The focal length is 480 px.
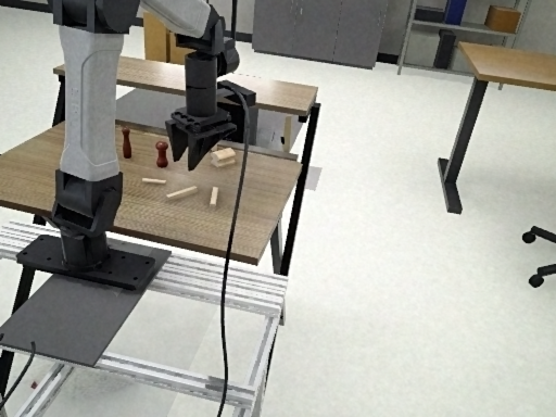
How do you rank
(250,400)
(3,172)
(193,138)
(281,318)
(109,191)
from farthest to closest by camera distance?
1. (281,318)
2. (3,172)
3. (193,138)
4. (109,191)
5. (250,400)

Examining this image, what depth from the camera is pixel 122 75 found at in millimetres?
1166

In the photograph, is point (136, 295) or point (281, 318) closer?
point (136, 295)

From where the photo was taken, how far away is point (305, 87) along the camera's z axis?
123.3cm

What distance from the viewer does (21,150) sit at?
1.067 meters

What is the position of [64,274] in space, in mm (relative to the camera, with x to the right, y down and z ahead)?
(-321, 99, 723)

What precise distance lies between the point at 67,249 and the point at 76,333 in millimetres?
132

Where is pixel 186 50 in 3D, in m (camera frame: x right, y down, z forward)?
(-0.468, -0.805, 2.451)

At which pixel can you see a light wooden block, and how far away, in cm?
(225,159), 108.9 cm

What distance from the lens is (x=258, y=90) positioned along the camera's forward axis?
3.839 feet

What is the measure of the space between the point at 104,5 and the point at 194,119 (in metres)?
0.326

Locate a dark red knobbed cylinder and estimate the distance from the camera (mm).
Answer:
[162,159], 1051 mm

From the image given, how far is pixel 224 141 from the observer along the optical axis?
121.9 cm

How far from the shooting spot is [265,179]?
1063 millimetres

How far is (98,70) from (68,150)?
120 mm

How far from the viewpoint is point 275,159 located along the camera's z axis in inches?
45.67

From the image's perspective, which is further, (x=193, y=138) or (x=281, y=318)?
(x=281, y=318)

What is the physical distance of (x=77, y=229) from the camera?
26.99 inches

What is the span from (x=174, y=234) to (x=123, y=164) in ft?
0.973
